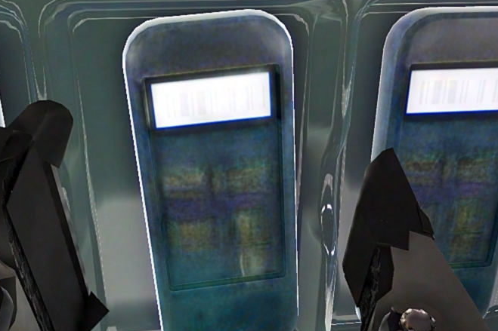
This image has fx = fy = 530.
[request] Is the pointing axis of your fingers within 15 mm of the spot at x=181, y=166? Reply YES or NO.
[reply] NO.
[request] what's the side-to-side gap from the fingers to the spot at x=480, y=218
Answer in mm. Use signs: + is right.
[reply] 97
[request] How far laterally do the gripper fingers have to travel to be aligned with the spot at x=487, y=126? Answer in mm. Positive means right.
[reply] 92
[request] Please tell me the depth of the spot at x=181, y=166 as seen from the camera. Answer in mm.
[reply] 178
